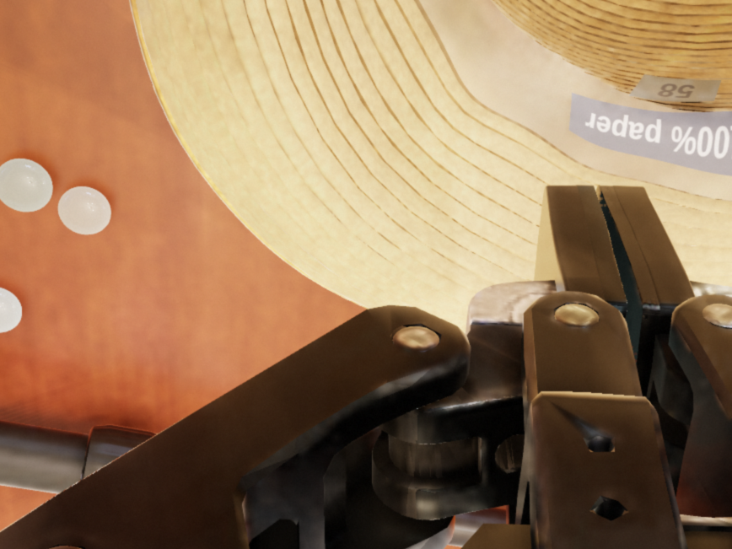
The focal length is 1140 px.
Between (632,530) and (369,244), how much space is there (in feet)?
0.65

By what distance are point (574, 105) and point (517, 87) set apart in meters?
0.02

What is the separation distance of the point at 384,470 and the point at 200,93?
0.488 feet

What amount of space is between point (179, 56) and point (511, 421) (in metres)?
0.15

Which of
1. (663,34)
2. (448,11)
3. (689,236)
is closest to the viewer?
(448,11)

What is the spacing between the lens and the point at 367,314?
12.6 cm

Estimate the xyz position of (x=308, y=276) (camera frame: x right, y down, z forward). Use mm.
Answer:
(-15, 0, 296)

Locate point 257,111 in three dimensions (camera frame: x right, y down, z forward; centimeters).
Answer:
(-2.4, -3.7, 25.8)

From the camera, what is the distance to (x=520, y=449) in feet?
0.43

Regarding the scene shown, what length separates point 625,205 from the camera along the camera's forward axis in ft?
0.52

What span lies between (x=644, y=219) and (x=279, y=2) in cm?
12.0

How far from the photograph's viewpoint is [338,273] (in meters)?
0.29

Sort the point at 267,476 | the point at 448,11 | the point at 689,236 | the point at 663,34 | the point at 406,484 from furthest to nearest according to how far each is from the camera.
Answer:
the point at 663,34, the point at 689,236, the point at 448,11, the point at 406,484, the point at 267,476

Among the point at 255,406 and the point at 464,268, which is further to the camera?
the point at 464,268

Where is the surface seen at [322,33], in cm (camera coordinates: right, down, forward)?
(-1.0, -5.4, 25.7)

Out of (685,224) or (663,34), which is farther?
(663,34)

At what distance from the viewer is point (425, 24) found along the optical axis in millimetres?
279

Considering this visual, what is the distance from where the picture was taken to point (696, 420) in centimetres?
11.9

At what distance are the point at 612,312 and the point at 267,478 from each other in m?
0.05

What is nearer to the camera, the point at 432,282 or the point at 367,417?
the point at 367,417

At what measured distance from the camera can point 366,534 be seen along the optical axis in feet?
0.42

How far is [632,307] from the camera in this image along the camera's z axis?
141 mm

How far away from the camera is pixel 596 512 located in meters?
0.09
